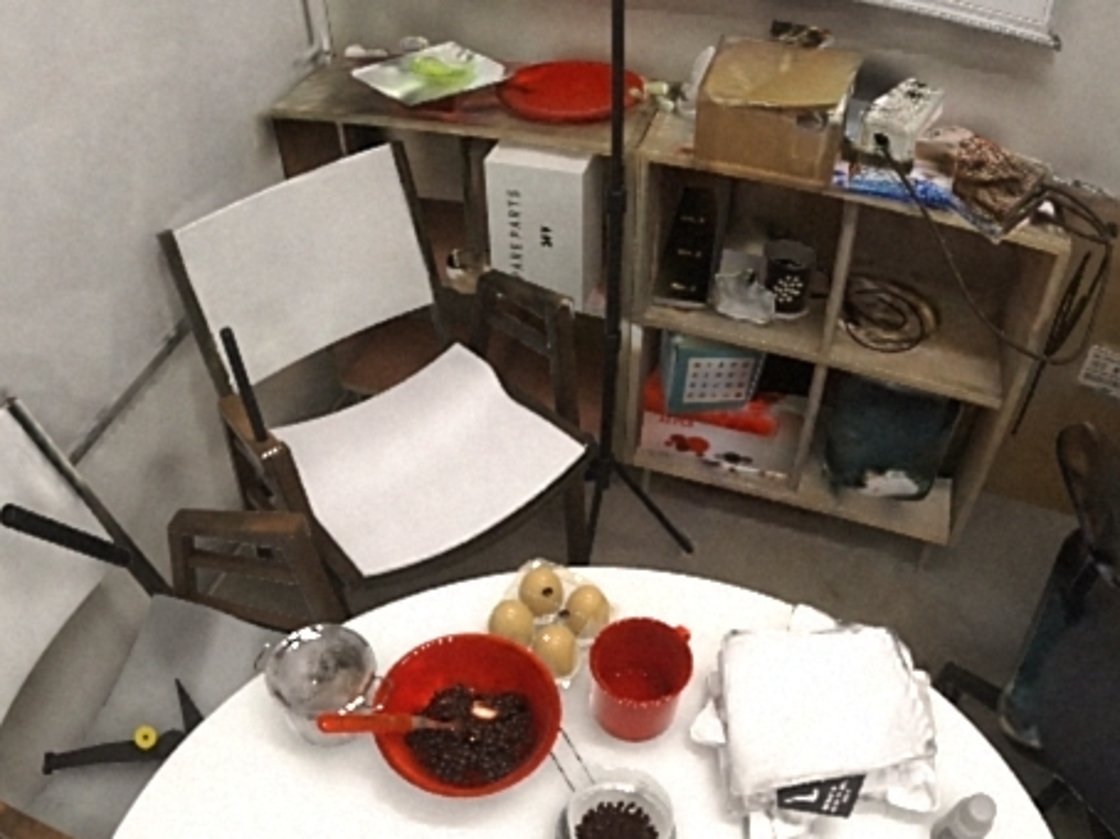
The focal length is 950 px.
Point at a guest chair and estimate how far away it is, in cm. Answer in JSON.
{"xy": [455, 438], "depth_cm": 158.5}
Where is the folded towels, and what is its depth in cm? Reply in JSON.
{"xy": [793, 692], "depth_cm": 76.9}
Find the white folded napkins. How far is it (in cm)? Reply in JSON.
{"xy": [788, 825], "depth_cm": 73.6}
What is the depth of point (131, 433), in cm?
155.3
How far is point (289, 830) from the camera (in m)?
0.810
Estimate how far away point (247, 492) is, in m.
1.620
